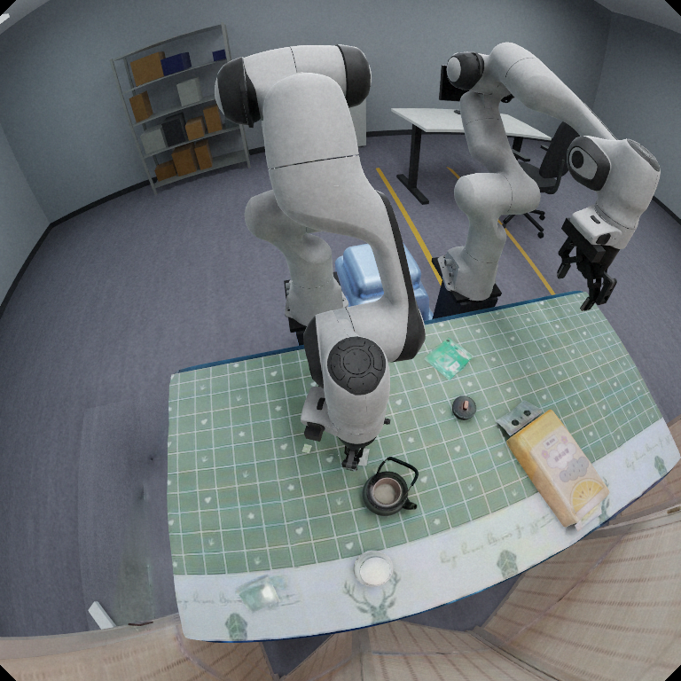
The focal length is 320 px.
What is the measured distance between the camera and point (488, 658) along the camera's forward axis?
1.769ft

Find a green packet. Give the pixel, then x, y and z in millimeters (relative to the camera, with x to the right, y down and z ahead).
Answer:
(451,354), at (294, 36, 824)

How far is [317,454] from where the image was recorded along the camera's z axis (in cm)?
69.1

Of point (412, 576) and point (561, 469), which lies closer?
point (412, 576)

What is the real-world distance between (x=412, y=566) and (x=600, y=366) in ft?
2.601

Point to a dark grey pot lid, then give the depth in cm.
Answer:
(462, 410), 71.4 cm

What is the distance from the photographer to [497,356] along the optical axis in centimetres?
81.9

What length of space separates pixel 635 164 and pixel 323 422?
2.079 feet

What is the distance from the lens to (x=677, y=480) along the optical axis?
72.6 centimetres

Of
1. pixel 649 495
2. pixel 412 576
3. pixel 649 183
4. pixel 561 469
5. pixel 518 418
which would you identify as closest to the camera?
pixel 649 183

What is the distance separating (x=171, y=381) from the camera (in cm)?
81.6

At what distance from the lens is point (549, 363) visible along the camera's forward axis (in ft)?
2.609

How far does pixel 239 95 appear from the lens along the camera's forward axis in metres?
0.305

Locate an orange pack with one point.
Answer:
(553, 449)

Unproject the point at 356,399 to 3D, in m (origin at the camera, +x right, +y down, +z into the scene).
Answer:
(0.019, 0.068, 0.368)

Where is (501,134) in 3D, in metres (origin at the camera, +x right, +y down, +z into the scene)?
(0.400, -0.512, 0.623)

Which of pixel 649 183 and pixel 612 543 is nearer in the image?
pixel 649 183

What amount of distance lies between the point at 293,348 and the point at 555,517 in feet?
2.605

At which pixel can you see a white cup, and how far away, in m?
[370, 564], 0.484 m

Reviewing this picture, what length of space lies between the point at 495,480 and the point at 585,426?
0.320m

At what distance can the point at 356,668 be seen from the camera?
41.4 cm
